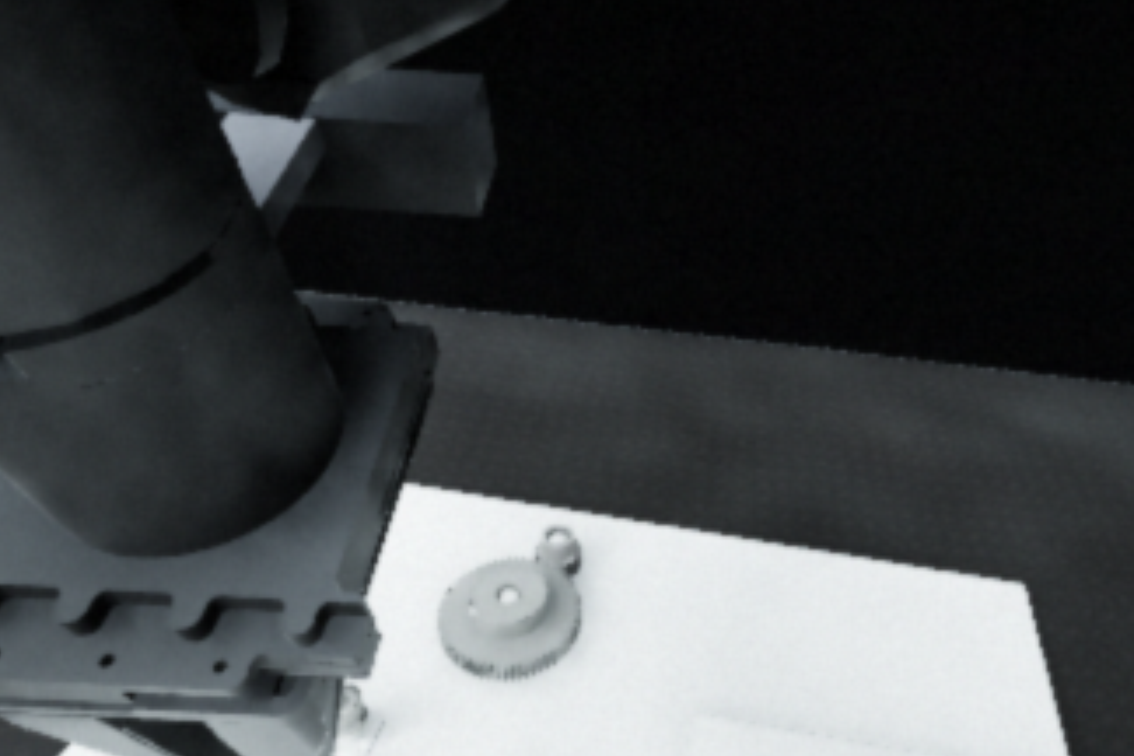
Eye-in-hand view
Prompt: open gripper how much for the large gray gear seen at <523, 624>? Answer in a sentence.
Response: I'd estimate 0.061 m.

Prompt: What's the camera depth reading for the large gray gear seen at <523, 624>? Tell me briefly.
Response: 0.323 m from the camera.

